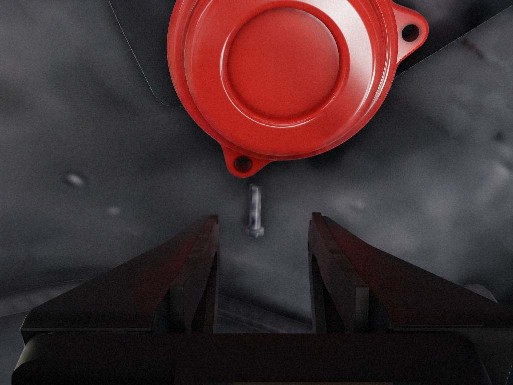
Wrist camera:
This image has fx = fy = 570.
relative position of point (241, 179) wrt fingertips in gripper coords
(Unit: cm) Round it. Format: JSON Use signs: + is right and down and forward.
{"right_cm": -1, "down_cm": 0, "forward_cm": 3}

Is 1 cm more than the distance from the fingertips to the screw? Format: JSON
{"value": false}

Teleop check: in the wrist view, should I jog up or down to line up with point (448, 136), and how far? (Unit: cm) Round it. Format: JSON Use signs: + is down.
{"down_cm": -2}

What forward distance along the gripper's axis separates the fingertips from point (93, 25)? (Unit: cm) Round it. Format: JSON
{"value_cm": 3}

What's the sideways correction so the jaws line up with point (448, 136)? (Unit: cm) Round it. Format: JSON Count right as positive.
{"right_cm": 6}

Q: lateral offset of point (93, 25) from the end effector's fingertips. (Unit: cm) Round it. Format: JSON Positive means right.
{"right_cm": -5}

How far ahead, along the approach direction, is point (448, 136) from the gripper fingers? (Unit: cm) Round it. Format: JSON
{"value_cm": 3}

